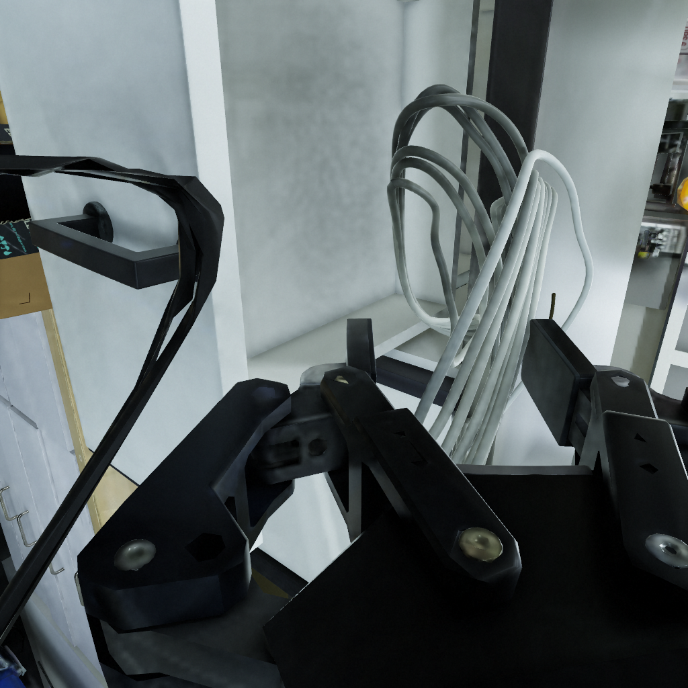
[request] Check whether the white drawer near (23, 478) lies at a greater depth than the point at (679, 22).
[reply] Yep.
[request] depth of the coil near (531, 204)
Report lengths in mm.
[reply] 163 mm.
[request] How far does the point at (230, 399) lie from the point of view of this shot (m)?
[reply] 0.115 m.
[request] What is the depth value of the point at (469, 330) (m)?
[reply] 0.276 m.
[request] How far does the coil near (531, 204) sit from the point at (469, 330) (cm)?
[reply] 11.9 cm.
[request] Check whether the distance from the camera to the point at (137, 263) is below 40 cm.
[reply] Yep.
